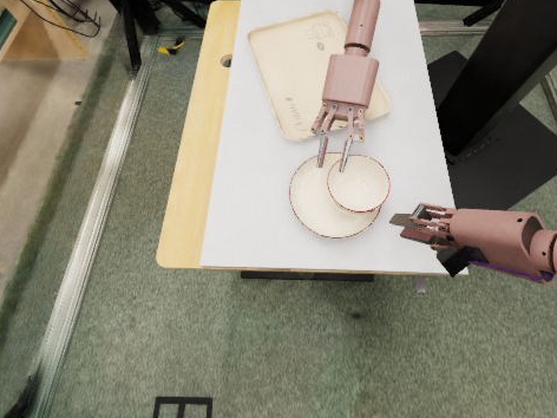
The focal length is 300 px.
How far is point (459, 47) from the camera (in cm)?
160.9
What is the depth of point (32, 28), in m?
1.47
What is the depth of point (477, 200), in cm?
89.5
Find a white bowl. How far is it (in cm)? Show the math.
Location: (351, 190)
Opposite edges: (329, 195), (388, 173)
Apparent size = sqrt((388 - 329)**2 + (195 - 173)**2) = 63 px
Actual size ~ 11.9 cm
Distance = focal length * actual size / apparent size = 300 * 11.9 / 63 = 56.7 cm
